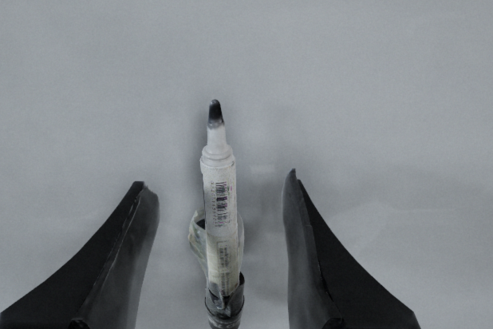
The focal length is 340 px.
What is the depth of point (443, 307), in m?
0.220
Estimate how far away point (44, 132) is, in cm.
14.8
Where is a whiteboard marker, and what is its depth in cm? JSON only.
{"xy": [225, 232], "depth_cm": 15.1}
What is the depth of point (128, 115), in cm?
14.4
